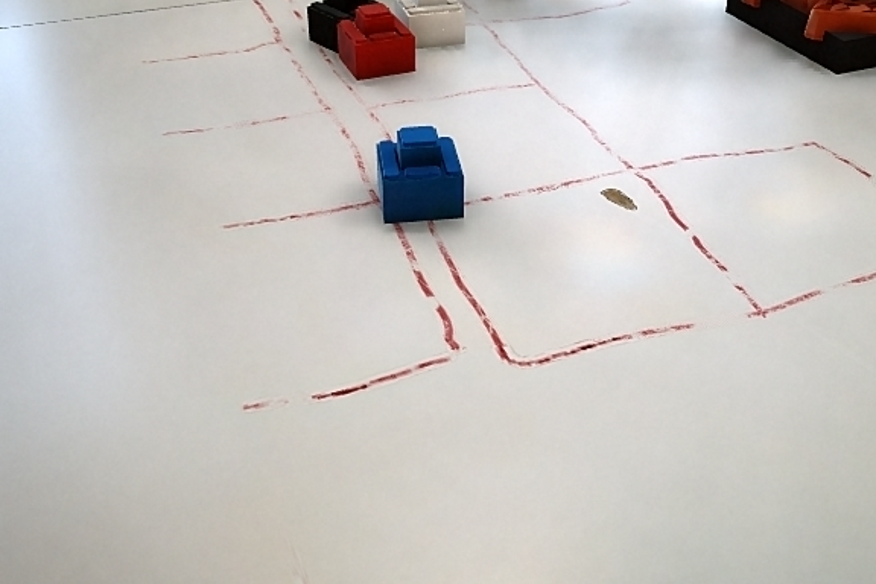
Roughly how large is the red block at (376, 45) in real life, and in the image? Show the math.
True size ≈ 3.7 cm
Endpoints: (370, 4), (381, 76)
Apparent size = √((381 − 370)² + (76 − 4)²) = 73 px
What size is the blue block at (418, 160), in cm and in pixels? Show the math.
True size ≈ 3.7 cm
Endpoints: (416, 126), (423, 220)
Apparent size = √((423 − 416)² + (220 − 126)²) = 94 px
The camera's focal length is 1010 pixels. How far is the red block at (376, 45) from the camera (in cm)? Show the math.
Distance = focal length × true size / apparent size = 1010 × 3.7 / 73 = 51.2 cm
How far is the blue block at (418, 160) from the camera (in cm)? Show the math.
Distance = focal length × true size / apparent size = 1010 × 3.7 / 94 = 39.8 cm
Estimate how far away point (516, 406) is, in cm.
31.1
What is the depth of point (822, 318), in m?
0.352
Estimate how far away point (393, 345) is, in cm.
33.5
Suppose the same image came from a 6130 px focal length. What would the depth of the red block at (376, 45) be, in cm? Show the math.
Distance = focal length × true size / apparent size = 6130 × 3.7 / 73 = 310.7 cm
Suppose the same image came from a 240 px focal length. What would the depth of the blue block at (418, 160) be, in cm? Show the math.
Distance = focal length × true size / apparent size = 240 × 3.7 / 94 = 9.4 cm
